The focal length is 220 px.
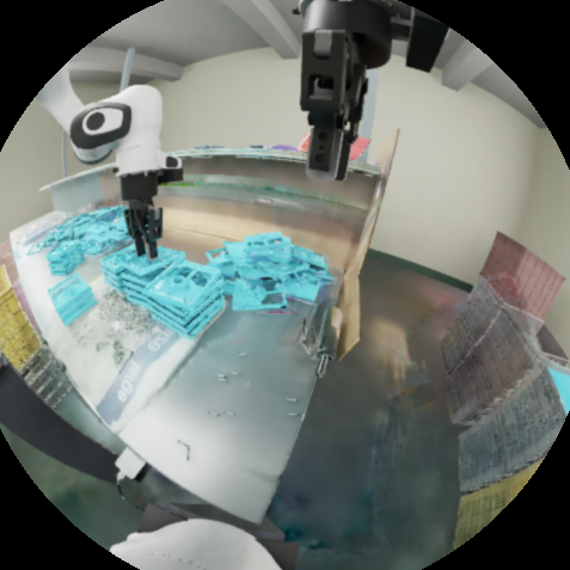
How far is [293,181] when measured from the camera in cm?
59.2

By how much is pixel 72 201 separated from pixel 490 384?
10.617 ft

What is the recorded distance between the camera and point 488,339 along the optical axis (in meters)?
0.867

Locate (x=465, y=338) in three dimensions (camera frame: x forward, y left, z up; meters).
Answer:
(1.166, -1.337, -0.385)

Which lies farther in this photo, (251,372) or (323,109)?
(251,372)

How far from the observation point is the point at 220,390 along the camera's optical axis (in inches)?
11.13

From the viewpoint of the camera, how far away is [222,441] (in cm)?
21.6

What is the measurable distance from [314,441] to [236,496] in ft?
2.866

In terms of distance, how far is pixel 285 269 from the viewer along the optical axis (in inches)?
19.33

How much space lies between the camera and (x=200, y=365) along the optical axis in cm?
31.4

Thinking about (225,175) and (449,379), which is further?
(449,379)

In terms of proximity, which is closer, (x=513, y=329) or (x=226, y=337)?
(x=226, y=337)

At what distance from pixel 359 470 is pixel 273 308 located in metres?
0.935

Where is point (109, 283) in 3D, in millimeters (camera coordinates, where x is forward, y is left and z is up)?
(398, 422, 6)

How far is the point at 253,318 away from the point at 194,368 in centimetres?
16.3

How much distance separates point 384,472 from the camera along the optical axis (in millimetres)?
680

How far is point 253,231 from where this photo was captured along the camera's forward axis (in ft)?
2.363
